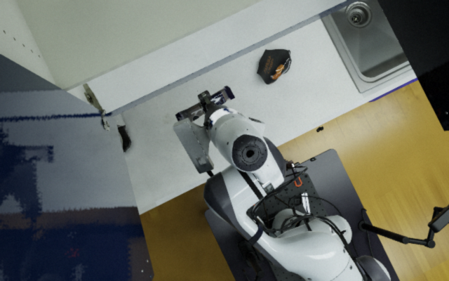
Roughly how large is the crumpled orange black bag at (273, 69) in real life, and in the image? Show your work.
Physical size ≈ 15.0 cm
Edges: (270, 84), (278, 49)
Size in pixels = √((278 - 270)² + (84 - 49)²) = 36 px
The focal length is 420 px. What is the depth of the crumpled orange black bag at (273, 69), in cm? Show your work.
Depth = focal length × physical size / size in pixels = 420 × 15.0 / 36 = 175.0 cm
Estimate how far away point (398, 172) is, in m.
2.64
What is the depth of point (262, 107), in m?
1.74
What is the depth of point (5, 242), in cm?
38.2
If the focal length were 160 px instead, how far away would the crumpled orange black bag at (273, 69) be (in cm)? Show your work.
Depth = focal length × physical size / size in pixels = 160 × 15.0 / 36 = 66.7 cm
